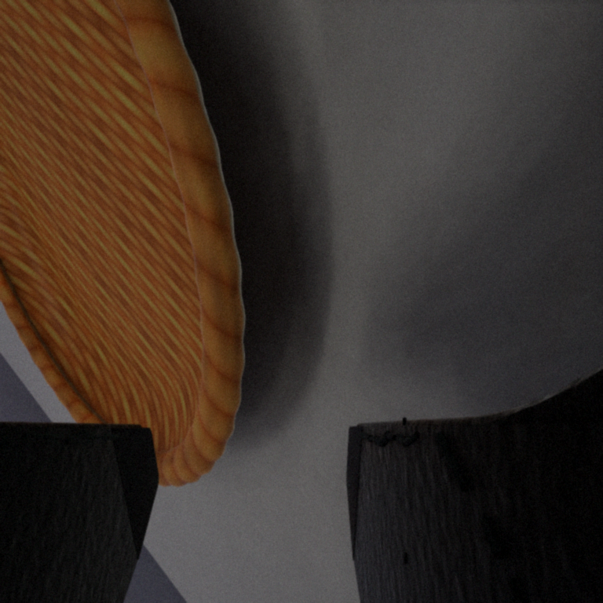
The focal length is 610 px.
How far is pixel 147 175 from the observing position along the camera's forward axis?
14.4cm

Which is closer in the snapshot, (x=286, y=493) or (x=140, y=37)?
(x=140, y=37)

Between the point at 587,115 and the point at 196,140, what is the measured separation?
57mm

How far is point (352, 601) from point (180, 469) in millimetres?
60

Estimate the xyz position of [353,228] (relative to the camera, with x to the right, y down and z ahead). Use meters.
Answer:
(0.010, -0.014, 0.113)

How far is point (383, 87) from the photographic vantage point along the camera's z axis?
0.10 metres

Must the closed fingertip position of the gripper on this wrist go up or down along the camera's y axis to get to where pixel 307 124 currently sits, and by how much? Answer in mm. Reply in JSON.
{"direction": "up", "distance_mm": 49}

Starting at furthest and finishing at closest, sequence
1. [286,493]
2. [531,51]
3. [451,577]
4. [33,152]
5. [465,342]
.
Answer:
[33,152]
[286,493]
[465,342]
[531,51]
[451,577]

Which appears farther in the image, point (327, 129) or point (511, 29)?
point (327, 129)

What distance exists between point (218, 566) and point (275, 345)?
128mm

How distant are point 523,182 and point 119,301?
0.13 meters

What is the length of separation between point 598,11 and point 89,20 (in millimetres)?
112

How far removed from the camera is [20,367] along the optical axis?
37.8 cm

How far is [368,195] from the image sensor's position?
10.8cm

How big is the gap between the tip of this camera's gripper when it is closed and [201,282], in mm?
28

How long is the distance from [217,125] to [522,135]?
72 millimetres

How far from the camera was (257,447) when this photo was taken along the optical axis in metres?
0.17

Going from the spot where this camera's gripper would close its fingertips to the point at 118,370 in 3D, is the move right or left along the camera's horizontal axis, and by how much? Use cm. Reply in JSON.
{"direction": "left", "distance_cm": 5.3}

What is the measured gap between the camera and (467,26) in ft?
0.27

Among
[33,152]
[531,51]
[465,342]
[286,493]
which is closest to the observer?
[531,51]

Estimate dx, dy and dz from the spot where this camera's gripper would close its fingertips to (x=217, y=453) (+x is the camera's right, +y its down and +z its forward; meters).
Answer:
(-0.010, 0.018, 0.045)

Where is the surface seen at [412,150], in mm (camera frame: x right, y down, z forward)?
(18, -24, 97)

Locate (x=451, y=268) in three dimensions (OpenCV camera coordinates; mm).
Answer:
(25, -5, 100)

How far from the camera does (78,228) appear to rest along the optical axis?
190mm

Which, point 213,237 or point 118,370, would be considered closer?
point 213,237

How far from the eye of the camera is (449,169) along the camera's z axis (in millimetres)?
93

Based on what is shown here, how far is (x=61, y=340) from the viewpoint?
8.91 inches
